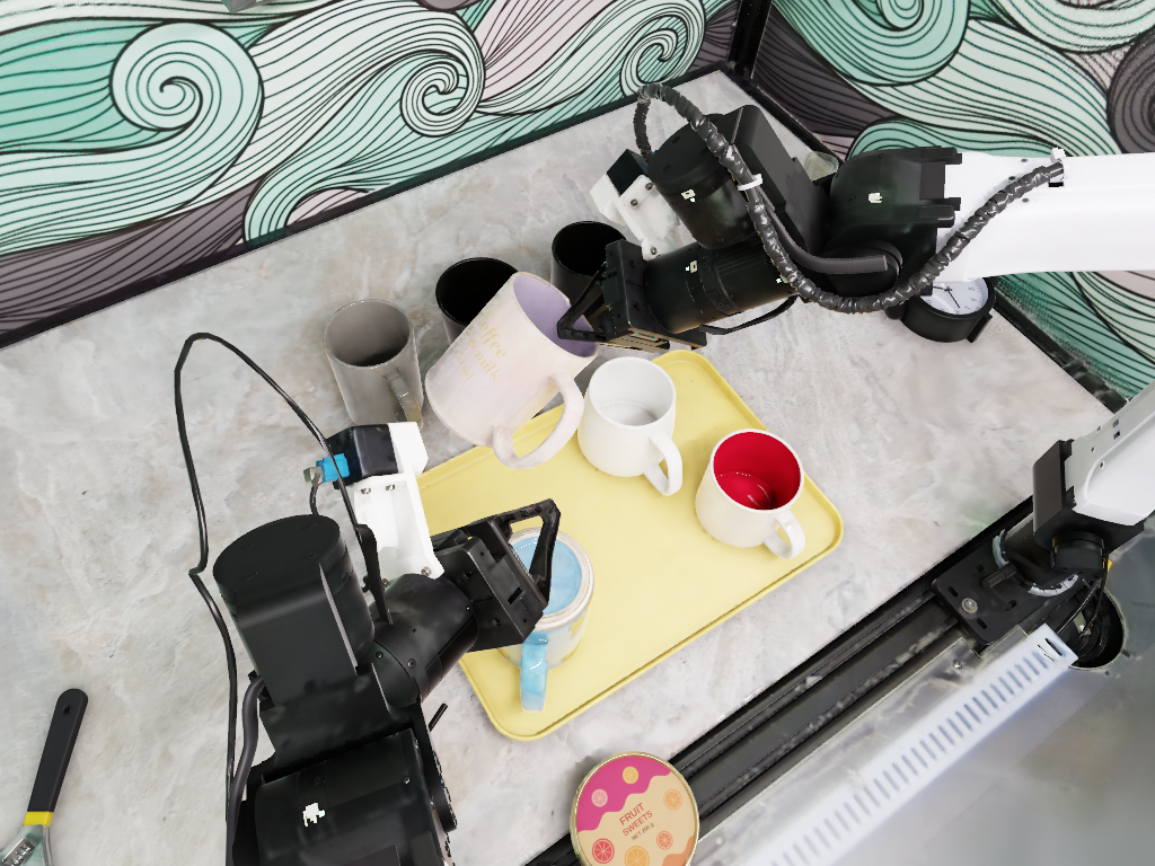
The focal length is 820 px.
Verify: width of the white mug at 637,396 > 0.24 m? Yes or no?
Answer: no
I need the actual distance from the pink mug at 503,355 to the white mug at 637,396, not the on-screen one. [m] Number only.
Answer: 0.268
